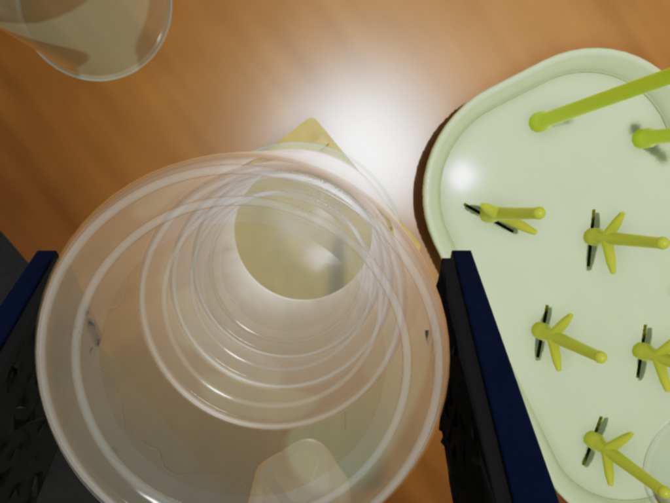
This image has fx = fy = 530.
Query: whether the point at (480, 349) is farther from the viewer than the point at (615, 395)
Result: Nope.
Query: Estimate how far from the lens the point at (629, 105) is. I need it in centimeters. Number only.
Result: 31.6
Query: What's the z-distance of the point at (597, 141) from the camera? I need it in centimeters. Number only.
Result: 31.6
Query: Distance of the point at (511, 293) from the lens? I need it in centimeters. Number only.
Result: 32.8
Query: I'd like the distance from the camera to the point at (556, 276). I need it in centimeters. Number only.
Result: 32.5
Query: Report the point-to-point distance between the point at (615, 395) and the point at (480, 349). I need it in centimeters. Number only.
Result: 30.3
